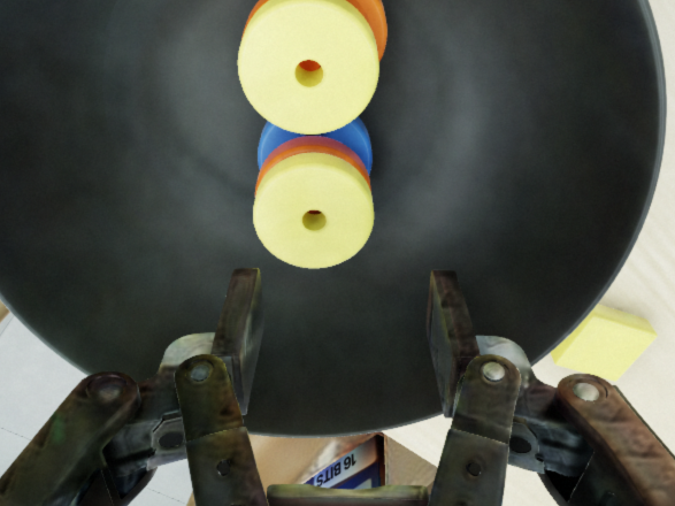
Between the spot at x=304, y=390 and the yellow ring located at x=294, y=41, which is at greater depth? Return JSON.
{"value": "spot at x=304, y=390"}
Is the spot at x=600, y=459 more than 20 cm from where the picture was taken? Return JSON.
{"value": false}
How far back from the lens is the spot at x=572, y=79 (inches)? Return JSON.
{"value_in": 6.3}
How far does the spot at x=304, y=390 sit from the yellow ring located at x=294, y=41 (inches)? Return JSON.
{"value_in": 4.5}
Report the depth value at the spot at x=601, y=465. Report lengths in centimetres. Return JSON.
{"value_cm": 11.6}
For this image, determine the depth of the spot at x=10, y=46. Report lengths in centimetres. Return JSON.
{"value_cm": 14.6}
